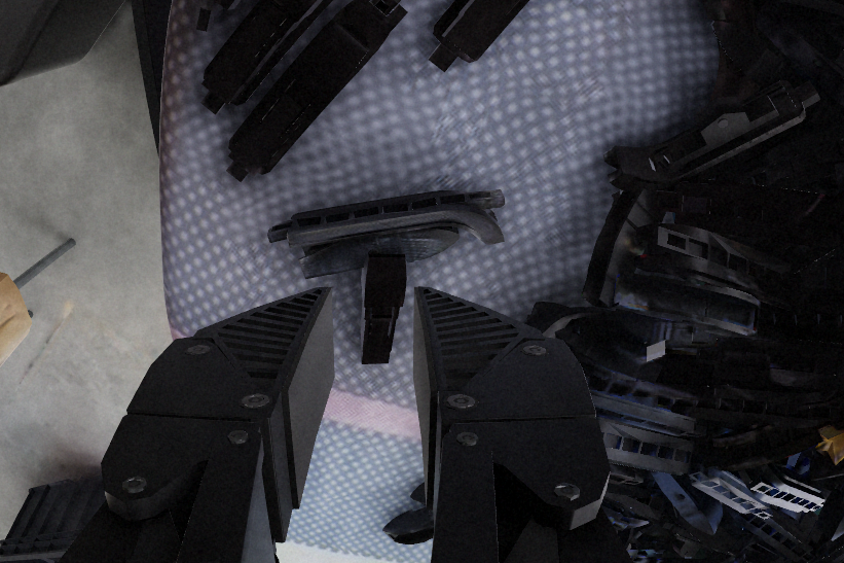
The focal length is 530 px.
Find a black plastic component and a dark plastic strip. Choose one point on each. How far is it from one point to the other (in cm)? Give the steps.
Black plastic component: pixel (665, 167), depth ≈ 15.8 cm
Dark plastic strip: pixel (404, 209), depth ≈ 17.3 cm
Offset across the image ≈ 8.8 cm
Depth offset = 17.3 − 15.8 = 1.5 cm
Straight-line distance = √(offset across the image² + depth offset²) = √(8.8² + 1.5²) = 8.9 cm
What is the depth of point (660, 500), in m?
0.234
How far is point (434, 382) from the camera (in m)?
0.089
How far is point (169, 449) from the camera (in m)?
0.066
